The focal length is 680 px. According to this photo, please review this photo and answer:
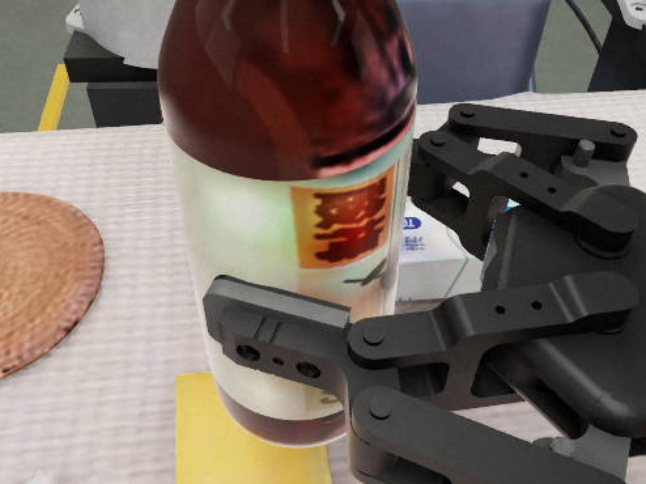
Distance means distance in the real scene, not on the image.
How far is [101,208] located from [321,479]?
0.252 meters

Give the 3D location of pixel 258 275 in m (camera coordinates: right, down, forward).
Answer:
(-0.016, 0.008, 0.169)

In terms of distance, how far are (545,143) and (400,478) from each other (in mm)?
118

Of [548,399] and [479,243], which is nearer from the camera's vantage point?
[548,399]

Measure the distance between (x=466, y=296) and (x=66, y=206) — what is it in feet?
1.165

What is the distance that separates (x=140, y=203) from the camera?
18.19 inches

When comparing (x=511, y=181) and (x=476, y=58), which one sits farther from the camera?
(x=476, y=58)

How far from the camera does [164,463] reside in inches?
13.10

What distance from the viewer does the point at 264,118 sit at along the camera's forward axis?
0.137 meters

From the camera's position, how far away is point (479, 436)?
5.61 inches

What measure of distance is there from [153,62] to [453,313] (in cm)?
45.2

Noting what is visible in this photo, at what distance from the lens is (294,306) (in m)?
0.167

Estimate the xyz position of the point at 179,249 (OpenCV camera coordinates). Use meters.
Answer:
(-0.091, 0.005, 0.433)

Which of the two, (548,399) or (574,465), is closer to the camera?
(574,465)

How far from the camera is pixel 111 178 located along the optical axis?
479 millimetres

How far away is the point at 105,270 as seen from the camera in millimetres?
419

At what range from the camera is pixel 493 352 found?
172mm

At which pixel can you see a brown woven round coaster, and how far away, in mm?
[35, 289], 400 mm
